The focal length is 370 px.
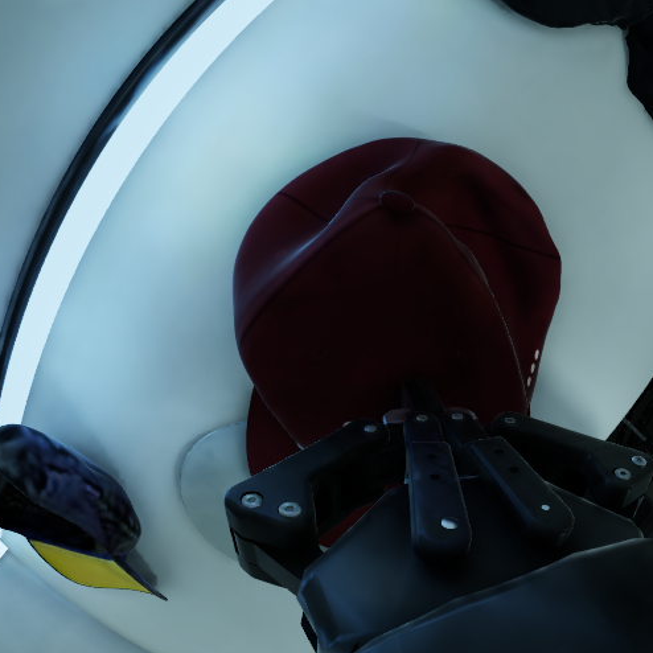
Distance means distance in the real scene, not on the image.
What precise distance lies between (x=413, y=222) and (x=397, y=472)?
94 mm

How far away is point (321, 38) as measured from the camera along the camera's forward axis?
0.20 meters

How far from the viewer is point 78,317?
0.25 m

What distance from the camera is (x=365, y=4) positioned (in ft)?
0.61

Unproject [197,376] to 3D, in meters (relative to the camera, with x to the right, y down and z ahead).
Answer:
(-0.092, 0.036, 0.252)

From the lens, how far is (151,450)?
271 mm

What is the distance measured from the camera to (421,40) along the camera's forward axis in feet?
0.63

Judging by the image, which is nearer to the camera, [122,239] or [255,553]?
[255,553]

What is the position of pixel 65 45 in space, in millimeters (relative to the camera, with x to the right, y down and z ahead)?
(-124, -129, 105)

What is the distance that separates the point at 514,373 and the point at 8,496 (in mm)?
477

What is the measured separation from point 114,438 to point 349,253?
265mm

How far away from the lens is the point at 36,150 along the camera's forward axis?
0.14 meters

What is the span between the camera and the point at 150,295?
0.793 ft

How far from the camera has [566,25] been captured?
6.56 inches

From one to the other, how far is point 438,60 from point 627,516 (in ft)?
0.86

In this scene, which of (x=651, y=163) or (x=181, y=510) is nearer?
(x=651, y=163)

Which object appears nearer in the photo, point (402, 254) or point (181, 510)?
point (402, 254)

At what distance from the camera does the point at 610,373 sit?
233mm

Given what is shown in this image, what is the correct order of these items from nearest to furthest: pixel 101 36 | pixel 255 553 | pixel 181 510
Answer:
pixel 255 553
pixel 101 36
pixel 181 510

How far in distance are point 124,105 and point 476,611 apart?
0.26m

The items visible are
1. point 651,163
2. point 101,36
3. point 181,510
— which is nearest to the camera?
point 101,36

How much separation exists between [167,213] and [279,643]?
0.47 m

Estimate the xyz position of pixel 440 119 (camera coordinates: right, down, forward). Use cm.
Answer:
(7.3, -13.3, 20.4)
